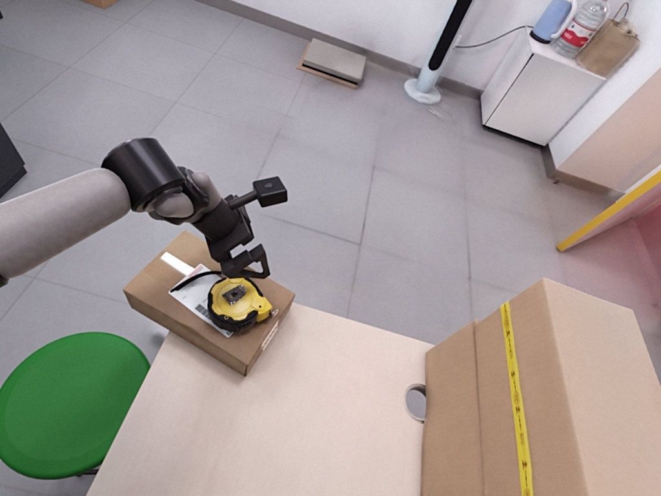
which one closer to camera, the surface at (277, 195) or the surface at (20, 402)?
Of the surface at (277, 195) and the surface at (20, 402), nearest the camera position is the surface at (277, 195).

Find the distance between the surface at (48, 491) and the camera.
The z-distance from the camera to the surface at (48, 491) is 102.4 cm.

Who's farther from the camera here, the surface at (344, 131) or the yellow tape measure at pixel (235, 305)?
Comparing the yellow tape measure at pixel (235, 305) and the surface at (344, 131), the more distant object is the surface at (344, 131).

Find the depth of the surface at (119, 223).
Measured from the camera, the surface at (119, 223) is 153.7 cm away.

I want to know how far the surface at (519, 478) is from the camera.
The surface at (519, 478) sits 39.7 cm from the camera.

Length of the straight line joining the surface at (277, 195) and the surface at (344, 131)?
Taking depth into account, the surface at (277, 195) and the surface at (344, 131) are 187.4 cm apart.

I want to know how far the surface at (106, 90) is from the camera.
The distance from the camera to the surface at (106, 90) comes out to 195.8 cm.

